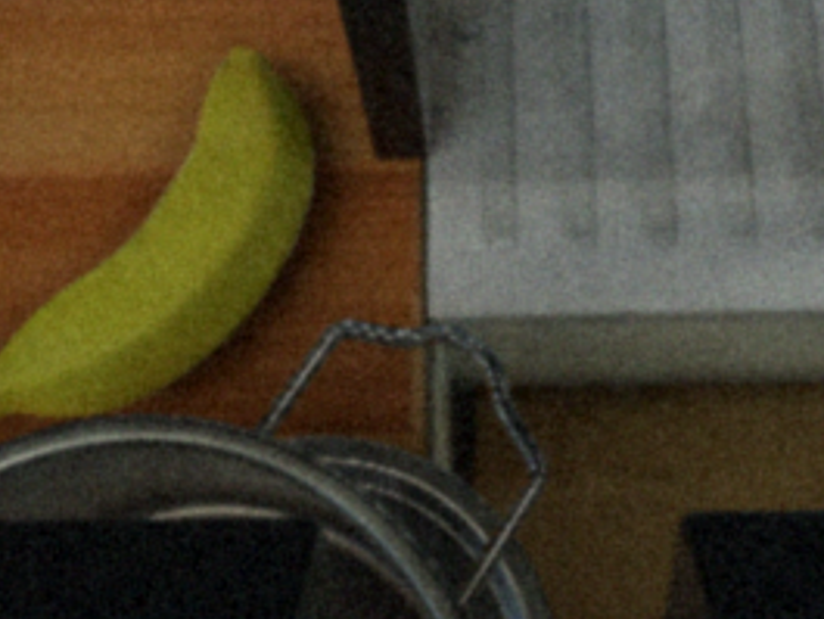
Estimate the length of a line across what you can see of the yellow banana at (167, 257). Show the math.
True size ≈ 8.3 cm
Endpoints: (18, 413), (304, 115)
Size in the image = √((304 - 18)² + (413 - 115)²) = 413 px
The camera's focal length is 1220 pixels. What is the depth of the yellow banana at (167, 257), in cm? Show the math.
Depth = focal length × true size / size in the image = 1220 × 8.3 / 413 = 24.5 cm
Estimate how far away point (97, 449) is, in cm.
15.3
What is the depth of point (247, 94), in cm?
25.8
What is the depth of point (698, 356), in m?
0.335
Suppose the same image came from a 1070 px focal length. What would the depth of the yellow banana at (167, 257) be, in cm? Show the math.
Depth = focal length × true size / size in the image = 1070 × 8.3 / 413 = 21.5 cm
